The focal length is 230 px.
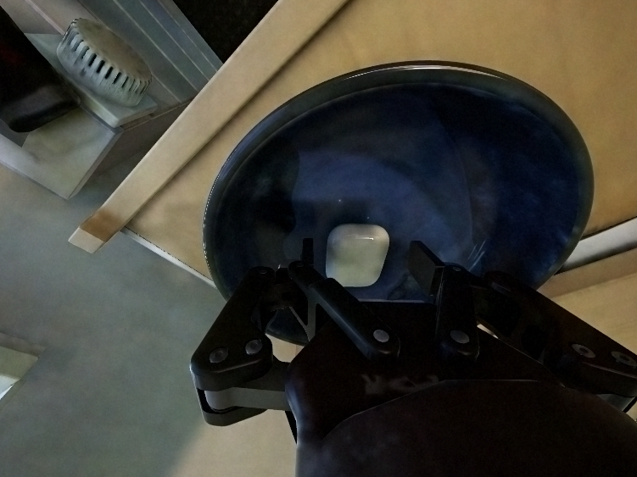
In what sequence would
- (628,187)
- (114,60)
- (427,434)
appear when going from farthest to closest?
(114,60)
(628,187)
(427,434)

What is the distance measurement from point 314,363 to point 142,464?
295 millimetres

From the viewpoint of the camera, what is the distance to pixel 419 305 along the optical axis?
96mm

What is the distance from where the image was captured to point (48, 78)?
0.585 feet

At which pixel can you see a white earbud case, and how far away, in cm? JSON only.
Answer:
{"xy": [365, 257], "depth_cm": 16.2}

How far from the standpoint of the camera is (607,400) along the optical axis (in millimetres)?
72

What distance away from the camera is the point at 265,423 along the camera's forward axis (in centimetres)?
34.9

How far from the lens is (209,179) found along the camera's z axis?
15.9 cm

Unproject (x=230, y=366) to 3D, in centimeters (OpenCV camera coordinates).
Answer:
(-2.5, 3.7, 6.6)

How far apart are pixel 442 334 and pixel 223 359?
0.223ft

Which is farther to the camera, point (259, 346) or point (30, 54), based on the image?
point (30, 54)

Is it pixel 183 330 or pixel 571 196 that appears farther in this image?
pixel 183 330

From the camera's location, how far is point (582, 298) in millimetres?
189

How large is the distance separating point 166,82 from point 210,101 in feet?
0.978

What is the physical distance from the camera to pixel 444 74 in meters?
0.066

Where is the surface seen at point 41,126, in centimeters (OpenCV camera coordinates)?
(-25.8, -10.5, 21.2)

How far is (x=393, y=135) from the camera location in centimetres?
12.5

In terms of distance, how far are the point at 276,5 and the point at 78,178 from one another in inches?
11.47
